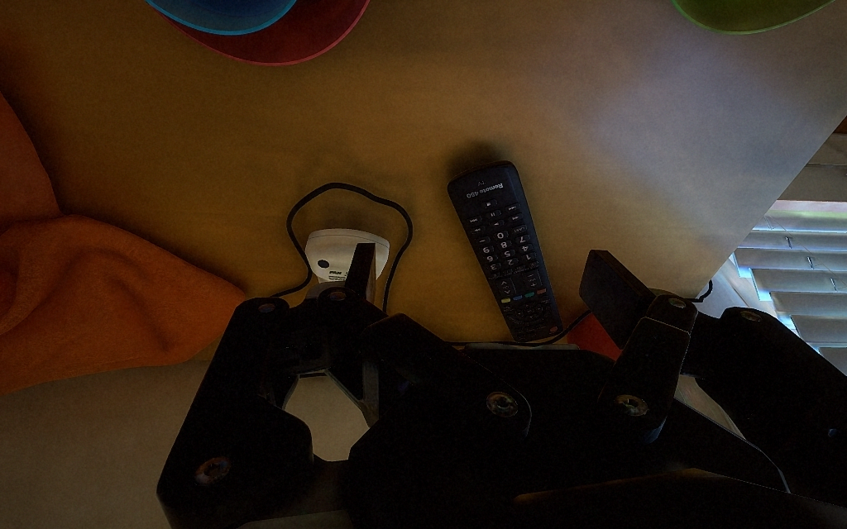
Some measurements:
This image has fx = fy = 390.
> How would you describe where the surface at 39,51 is, relative to the fingers, on all three gripper axes, in cm?
Left by 24.4cm / up by 8.0cm / forward by 11.6cm.
> What is the fingertip distance to the black remote control, in cm?
15.3cm.
> from the fingertips, is the black cable at 288,221 under 9.3cm away
No.
